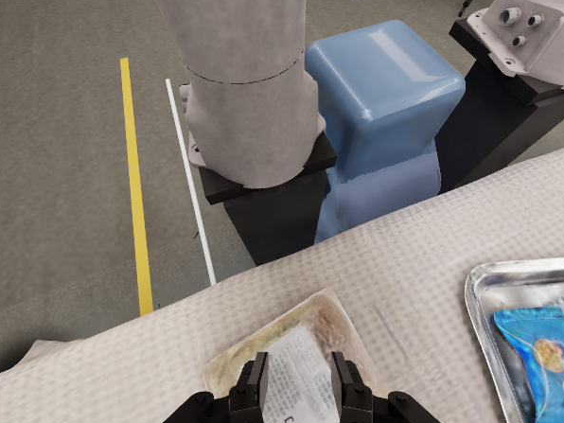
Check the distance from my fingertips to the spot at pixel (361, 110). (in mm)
~321 mm.
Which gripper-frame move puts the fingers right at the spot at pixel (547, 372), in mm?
215 mm to the right, 36 mm down and 66 mm forward.
